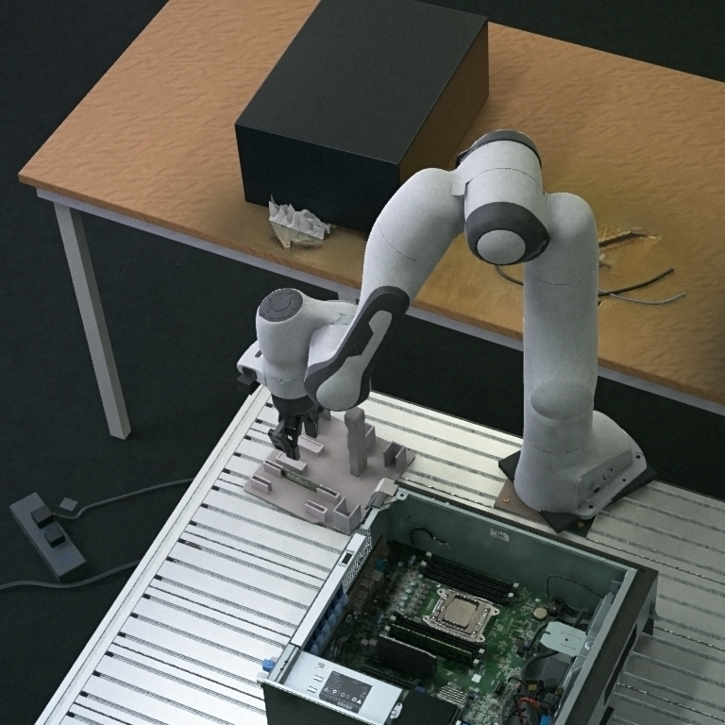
range to the spot at pixel x=121, y=408: 431 centimetres.
distance the spot at pixel x=522, y=77 to the crumpled paper @ x=285, y=216: 61 centimetres.
closer to viewer the crumpled paper @ x=285, y=216 vs the silver cpu @ x=465, y=611: The silver cpu.
closer: the spot at pixel x=25, y=392 or the spot at pixel x=264, y=318: The spot at pixel x=264, y=318.
closest between the spot at pixel x=405, y=604 and the spot at pixel x=161, y=21: The spot at pixel x=405, y=604.
